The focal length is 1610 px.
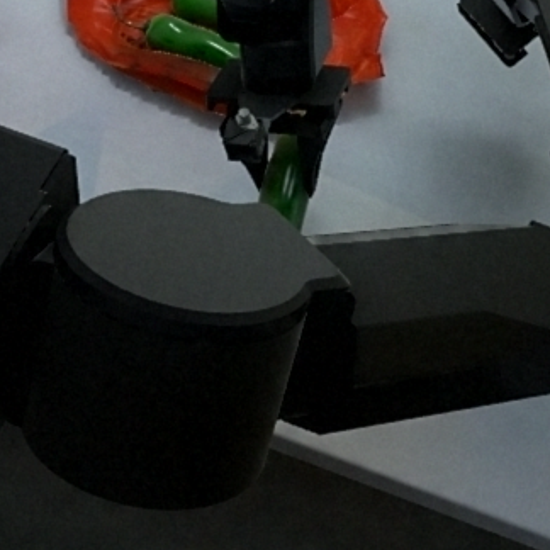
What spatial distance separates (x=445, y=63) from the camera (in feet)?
4.82

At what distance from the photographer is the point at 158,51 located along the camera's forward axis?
55.52 inches

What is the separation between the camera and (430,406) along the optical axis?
2.763 feet

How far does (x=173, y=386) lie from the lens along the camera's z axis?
713 mm

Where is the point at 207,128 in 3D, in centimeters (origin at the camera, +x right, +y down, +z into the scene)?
(-5.9, -12.9, 141.7)

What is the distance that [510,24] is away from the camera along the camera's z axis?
1.25 metres

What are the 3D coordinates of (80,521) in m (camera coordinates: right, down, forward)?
(-0.235, 0.299, 2.014)

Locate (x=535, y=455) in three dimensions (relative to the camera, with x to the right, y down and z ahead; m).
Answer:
(0.203, 0.141, 1.256)

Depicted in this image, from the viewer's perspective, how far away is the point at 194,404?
72.0 cm

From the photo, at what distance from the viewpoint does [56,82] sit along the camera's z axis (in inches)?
56.62

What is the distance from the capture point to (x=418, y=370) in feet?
2.64

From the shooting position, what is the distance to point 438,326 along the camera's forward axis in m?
0.81
